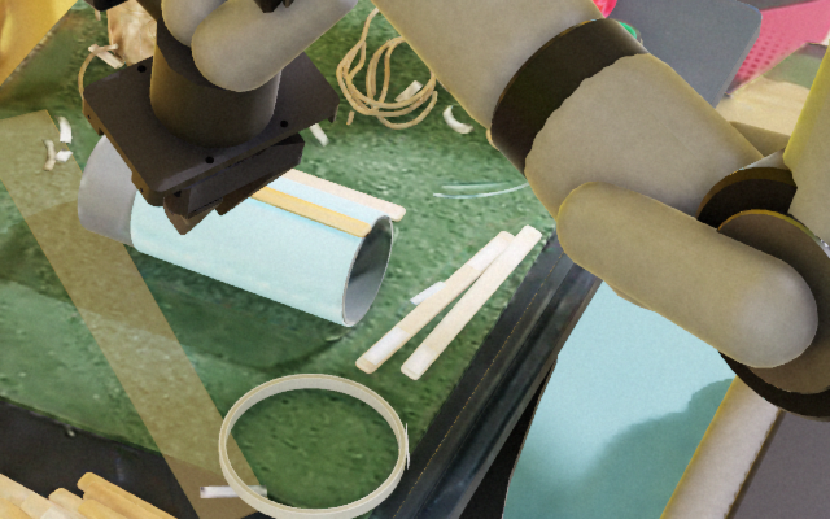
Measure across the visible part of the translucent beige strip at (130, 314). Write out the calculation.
Actual span ~ 4.1 cm
Edge pixels: (93, 336), (155, 300)
Apparent span = sqrt((155 - 93)**2 + (336 - 300)**2) = 72 px
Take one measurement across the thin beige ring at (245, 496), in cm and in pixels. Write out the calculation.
Actual span ~ 9.5 cm
Edge pixels: (219, 446), (406, 446)
Apparent span = 406 - 219 = 187 px
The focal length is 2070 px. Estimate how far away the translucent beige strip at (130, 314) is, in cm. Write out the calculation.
Distance = focal length * actual span / apparent span = 2070 * 4.1 / 72 = 117.9 cm
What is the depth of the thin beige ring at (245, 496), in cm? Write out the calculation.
Distance = focal length * actual span / apparent span = 2070 * 9.5 / 187 = 105.2 cm
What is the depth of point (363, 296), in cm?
113.1
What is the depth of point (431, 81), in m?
1.255
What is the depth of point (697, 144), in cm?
70.7
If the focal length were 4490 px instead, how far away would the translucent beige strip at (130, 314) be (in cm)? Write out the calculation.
Distance = focal length * actual span / apparent span = 4490 * 4.1 / 72 = 255.7 cm
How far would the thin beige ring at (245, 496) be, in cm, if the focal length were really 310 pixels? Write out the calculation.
Distance = focal length * actual span / apparent span = 310 * 9.5 / 187 = 15.7 cm
